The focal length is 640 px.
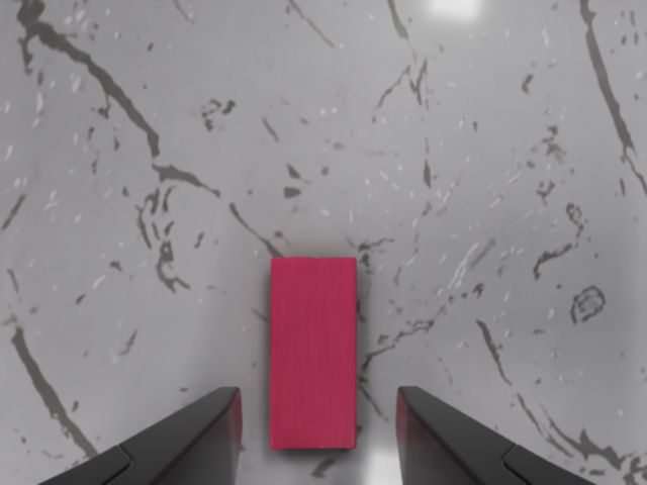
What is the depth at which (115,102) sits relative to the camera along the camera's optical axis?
5.99 inches

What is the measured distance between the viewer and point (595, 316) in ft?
0.514

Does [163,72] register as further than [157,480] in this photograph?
Yes

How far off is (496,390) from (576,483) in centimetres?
7.9

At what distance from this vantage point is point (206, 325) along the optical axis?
0.496 ft

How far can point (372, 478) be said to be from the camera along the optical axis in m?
0.152

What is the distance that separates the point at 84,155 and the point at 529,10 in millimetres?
114

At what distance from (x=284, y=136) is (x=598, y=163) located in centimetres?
7.8

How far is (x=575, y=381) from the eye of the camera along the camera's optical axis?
0.156 m

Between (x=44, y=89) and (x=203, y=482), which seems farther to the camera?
(x=44, y=89)

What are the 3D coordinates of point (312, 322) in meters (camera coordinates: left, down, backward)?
(0.002, 0.018, -0.146)

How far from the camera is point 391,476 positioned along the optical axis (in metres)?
0.152

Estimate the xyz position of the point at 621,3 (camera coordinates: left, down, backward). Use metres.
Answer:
(-0.074, -0.060, -0.160)

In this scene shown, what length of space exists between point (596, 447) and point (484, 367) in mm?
34

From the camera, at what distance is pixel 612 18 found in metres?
0.160

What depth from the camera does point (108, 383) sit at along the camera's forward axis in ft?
0.490
